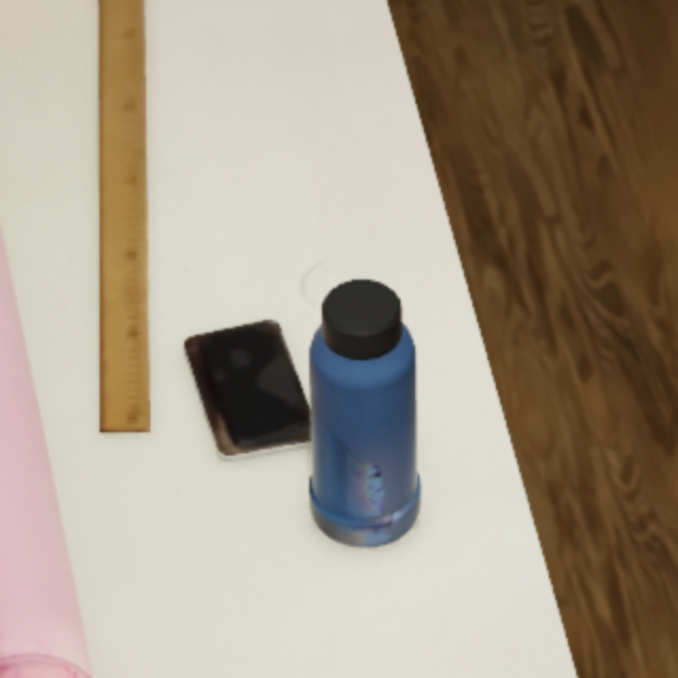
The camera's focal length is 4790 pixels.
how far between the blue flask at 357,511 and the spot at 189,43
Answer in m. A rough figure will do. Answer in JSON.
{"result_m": 0.7}

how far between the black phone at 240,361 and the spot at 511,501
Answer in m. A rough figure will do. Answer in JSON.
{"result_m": 0.3}

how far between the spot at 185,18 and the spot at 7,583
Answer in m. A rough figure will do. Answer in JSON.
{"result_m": 0.8}

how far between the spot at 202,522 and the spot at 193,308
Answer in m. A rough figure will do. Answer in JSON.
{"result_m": 0.3}

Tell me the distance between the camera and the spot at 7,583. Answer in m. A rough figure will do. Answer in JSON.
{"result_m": 3.9}

